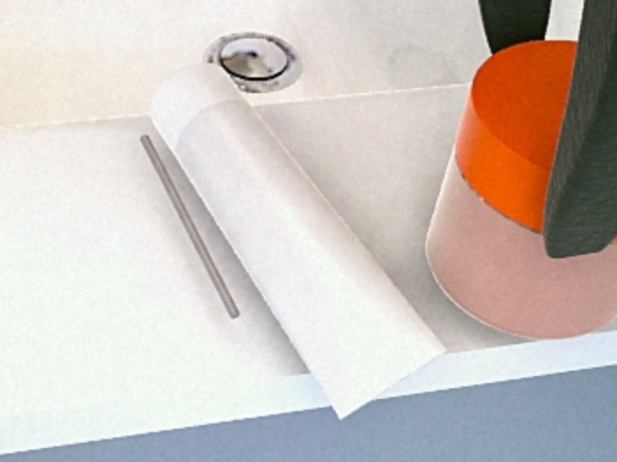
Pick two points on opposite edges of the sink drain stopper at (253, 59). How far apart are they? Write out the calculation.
Physical span ≈ 3.6 cm
Opposite edges: (221, 59), (286, 59)
Span in pixels = 286 − 221 = 65 px
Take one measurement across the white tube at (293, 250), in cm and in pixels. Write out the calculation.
Physical span ≈ 2.8 cm
Opposite edges: (251, 278), (341, 219)
Span in pixels = √((341 − 251)² + (278 − 219)²) = 108 px
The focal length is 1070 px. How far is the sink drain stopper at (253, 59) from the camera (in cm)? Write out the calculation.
Distance = focal length × physical span / span in pixels = 1070 × 3.6 / 65 = 59.3 cm
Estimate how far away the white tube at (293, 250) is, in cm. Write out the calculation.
Distance = focal length × physical span / span in pixels = 1070 × 2.8 / 108 = 27.7 cm
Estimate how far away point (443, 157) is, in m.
0.336
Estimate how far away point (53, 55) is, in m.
0.584
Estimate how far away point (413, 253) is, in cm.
30.8
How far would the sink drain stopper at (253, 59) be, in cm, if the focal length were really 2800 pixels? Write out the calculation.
Distance = focal length × physical span / span in pixels = 2800 × 3.6 / 65 = 155.1 cm
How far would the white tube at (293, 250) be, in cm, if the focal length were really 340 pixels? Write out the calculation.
Distance = focal length × physical span / span in pixels = 340 × 2.8 / 108 = 8.8 cm
